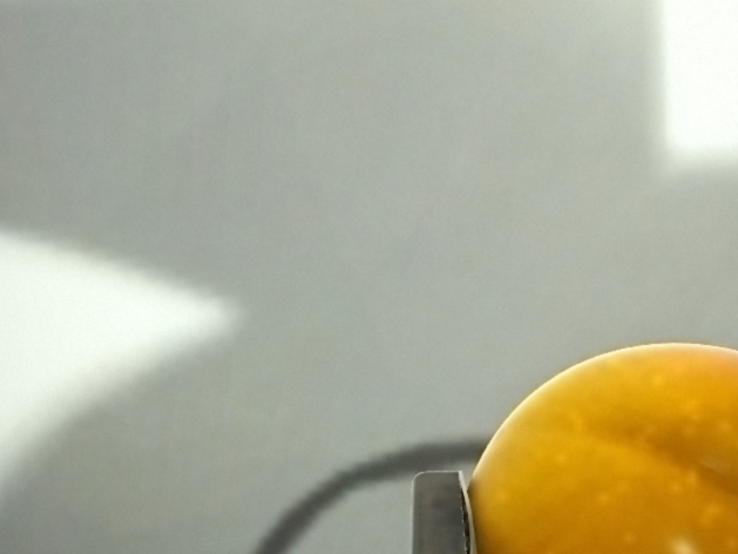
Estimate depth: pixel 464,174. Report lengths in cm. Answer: 23.4
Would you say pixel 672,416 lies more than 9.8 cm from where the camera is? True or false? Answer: True.
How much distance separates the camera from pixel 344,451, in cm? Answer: 25.1
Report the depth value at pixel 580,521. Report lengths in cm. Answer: 13.1
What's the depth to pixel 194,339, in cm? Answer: 24.7
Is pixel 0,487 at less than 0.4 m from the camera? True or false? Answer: True.
